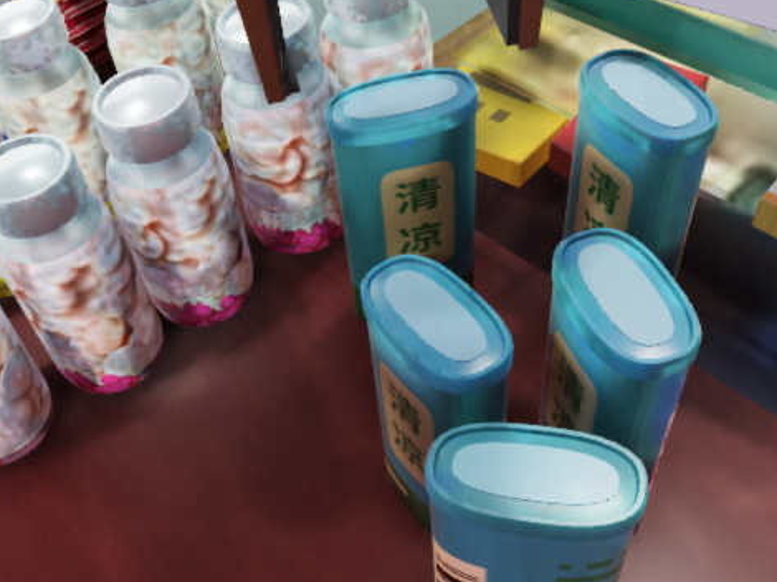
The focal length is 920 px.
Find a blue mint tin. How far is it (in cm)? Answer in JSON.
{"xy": [514, 528], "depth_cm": 16.8}
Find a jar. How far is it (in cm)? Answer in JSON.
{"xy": [76, 300], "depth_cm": 26.1}
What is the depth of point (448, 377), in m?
0.188
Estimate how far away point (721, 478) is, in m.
0.249
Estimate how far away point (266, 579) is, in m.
0.254
